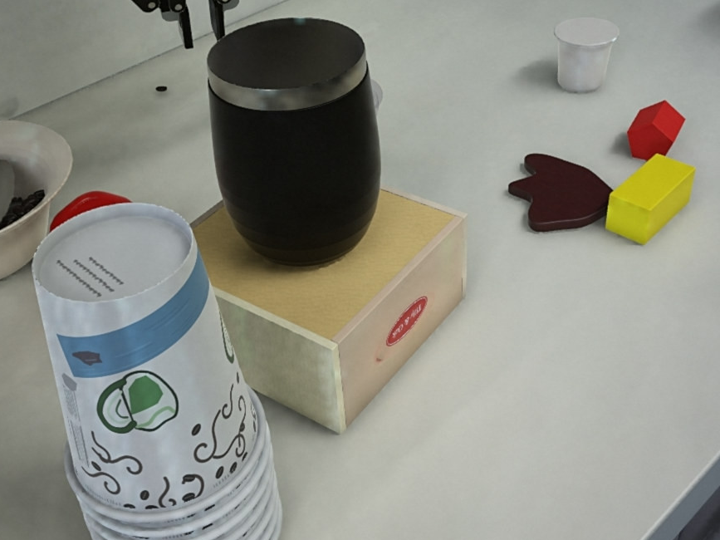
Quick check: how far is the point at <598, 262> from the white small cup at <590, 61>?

21.4 centimetres

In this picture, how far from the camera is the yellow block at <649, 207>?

57.8 centimetres

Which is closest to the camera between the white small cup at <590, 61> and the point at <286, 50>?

the point at <286, 50>

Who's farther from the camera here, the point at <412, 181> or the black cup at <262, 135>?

the point at <412, 181>

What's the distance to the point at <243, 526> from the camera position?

40.7 centimetres

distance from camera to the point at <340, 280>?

49.0 centimetres

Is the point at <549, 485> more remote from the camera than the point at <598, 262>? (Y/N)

N

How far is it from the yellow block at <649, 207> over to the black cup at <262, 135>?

26.7 centimetres

